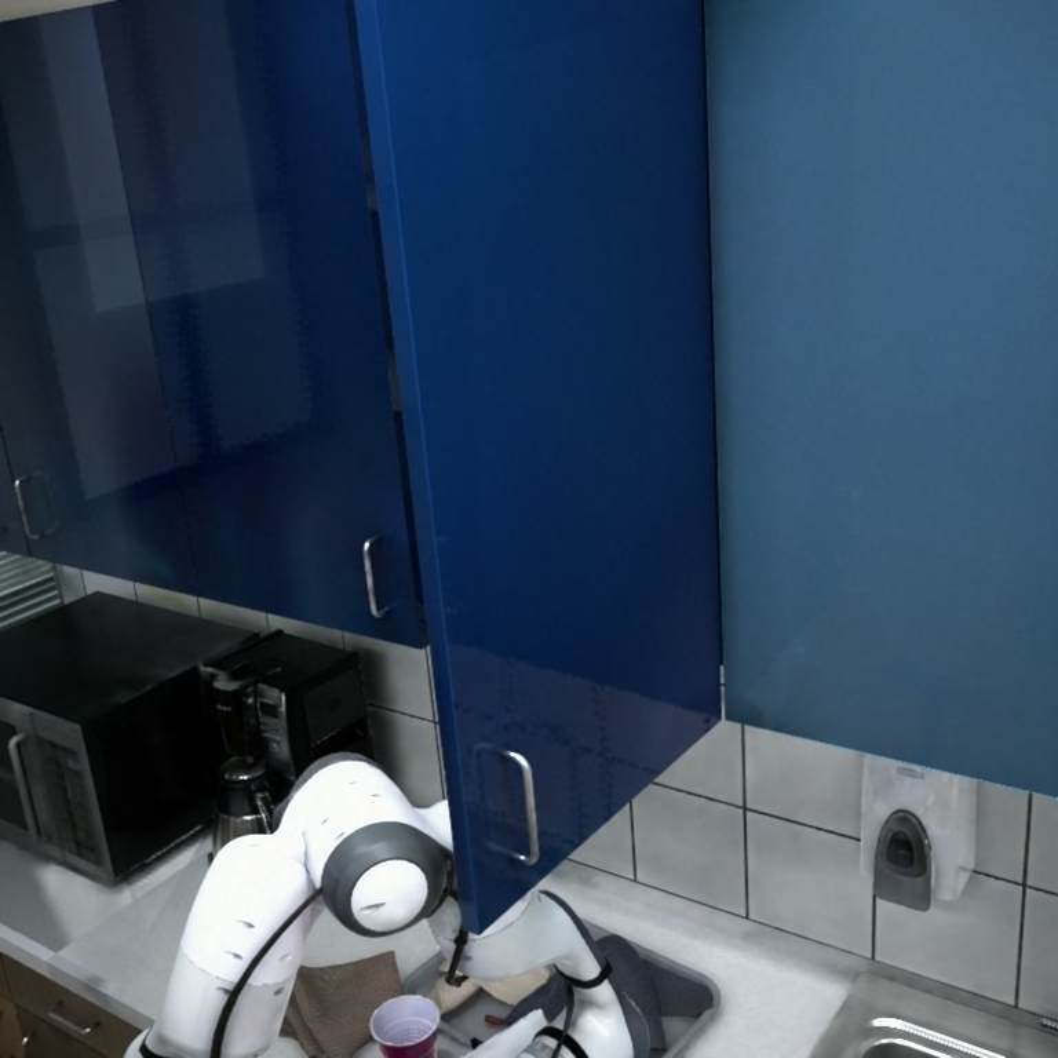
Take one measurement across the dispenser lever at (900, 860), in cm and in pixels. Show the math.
Real span: about 7.7 cm
Edges: (875, 860), (933, 860)
Span in the image = 933 - 875 = 58 px
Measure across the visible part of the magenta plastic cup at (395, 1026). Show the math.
Real span: about 9.3 cm
Edges: (369, 1026), (437, 1026)
Span in the image = 437 - 369 = 68 px
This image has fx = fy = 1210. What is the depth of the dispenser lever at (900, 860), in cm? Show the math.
Depth = focal length * real span / span in the image = 1210 * 7.7 / 58 = 160.6 cm
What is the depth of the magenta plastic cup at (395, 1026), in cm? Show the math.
Depth = focal length * real span / span in the image = 1210 * 9.3 / 68 = 165.5 cm
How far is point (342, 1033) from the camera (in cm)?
170.1
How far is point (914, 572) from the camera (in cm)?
116.4
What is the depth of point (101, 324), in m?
1.761
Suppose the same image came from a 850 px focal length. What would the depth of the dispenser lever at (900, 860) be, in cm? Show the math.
Depth = focal length * real span / span in the image = 850 * 7.7 / 58 = 112.8 cm
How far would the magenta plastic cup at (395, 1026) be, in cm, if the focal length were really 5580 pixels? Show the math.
Depth = focal length * real span / span in the image = 5580 * 9.3 / 68 = 763.1 cm
